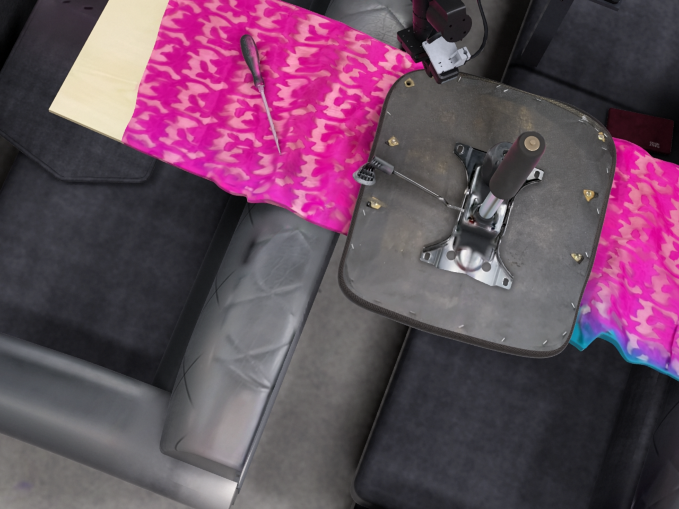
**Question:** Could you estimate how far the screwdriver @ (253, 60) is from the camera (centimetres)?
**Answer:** I'd estimate 260 centimetres.

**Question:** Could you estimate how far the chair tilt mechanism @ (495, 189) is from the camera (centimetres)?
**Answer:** I'd estimate 229 centimetres.

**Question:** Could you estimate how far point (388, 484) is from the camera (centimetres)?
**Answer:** I'd estimate 282 centimetres.

